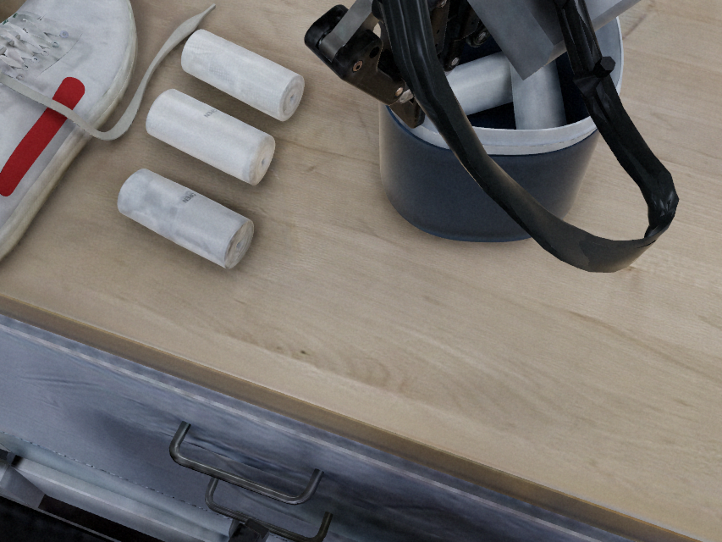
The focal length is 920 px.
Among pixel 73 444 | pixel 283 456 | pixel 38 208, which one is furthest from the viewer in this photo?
pixel 73 444

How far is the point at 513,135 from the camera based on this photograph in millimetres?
476

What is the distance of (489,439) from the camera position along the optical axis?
1.697 ft

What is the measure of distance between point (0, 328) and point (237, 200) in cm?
18.0

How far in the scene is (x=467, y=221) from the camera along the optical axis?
55.3 cm

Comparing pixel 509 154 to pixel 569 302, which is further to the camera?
pixel 569 302

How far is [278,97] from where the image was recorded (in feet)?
1.945

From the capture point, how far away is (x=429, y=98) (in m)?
0.181

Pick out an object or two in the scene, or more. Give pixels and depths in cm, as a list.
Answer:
- white cylinder (218, 140): 57.4 cm
- drawer (143, 522): 114.2 cm

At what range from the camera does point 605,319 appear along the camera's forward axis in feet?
1.805

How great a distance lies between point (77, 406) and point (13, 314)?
187 millimetres

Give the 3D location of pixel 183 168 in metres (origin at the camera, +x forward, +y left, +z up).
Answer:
(0.604, 0.117, 0.068)

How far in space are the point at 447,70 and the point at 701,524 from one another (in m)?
0.276

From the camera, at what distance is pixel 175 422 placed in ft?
2.165

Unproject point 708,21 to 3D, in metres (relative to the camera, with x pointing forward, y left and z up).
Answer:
(0.656, -0.248, 0.177)

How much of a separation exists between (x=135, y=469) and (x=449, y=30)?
64.0cm

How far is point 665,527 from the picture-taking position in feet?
1.619

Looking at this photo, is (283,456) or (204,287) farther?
(283,456)
